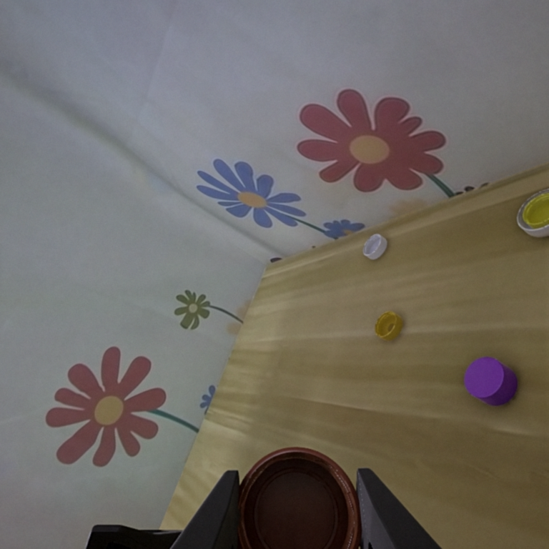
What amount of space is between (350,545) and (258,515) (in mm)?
26

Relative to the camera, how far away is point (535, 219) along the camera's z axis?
35.7 cm

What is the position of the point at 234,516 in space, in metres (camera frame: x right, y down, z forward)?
(-0.008, 0.052, 0.091)

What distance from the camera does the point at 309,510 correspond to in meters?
0.111

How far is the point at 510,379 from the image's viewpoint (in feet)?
0.987

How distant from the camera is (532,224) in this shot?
0.345 m

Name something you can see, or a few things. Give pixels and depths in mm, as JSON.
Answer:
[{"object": "golden yellow bottle cap", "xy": [385, 331], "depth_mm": 447}, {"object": "purple bottle cap", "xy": [502, 382], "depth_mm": 297}]

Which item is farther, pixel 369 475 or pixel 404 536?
pixel 369 475

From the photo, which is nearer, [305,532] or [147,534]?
[305,532]

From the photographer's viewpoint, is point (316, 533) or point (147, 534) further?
point (147, 534)

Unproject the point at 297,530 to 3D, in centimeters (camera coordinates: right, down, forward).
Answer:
(0.6, 6.5, 10.9)

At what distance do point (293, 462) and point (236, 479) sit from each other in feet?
0.081

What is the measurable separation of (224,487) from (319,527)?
35 millimetres

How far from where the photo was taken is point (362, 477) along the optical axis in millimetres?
94

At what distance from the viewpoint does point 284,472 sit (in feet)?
0.376

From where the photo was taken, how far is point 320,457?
4.03 inches

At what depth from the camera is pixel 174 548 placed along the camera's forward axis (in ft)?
0.227
